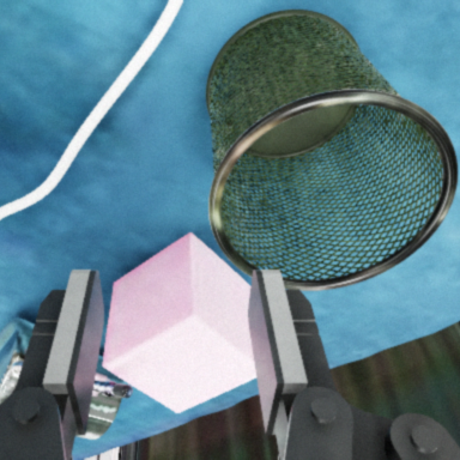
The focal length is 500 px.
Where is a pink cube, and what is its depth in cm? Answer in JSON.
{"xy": [191, 314], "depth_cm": 26.6}
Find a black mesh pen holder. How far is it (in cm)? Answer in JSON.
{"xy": [297, 108], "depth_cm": 15.5}
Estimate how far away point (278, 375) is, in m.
0.11
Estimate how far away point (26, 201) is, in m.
0.25
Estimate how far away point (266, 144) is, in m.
0.27
